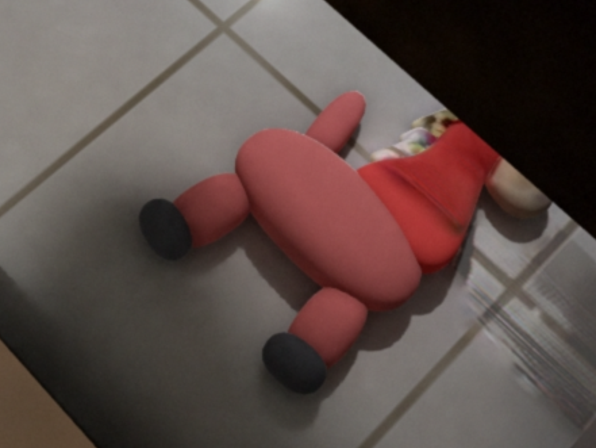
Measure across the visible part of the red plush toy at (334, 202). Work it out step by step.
Physical size ≈ 18.8 cm
Edges: (276, 128), (408, 298)
Size in the image = sqrt((408 - 276)^2 + (298 - 128)^2) = 215 px
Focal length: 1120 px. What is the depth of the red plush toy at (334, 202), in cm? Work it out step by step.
Distance = focal length * physical size / size in the image = 1120 * 18.8 / 215 = 97.9 cm
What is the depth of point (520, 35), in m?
0.428
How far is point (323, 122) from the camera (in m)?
1.041
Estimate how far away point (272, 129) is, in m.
1.024
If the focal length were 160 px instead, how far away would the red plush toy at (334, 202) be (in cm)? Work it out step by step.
Distance = focal length * physical size / size in the image = 160 * 18.8 / 215 = 14.0 cm
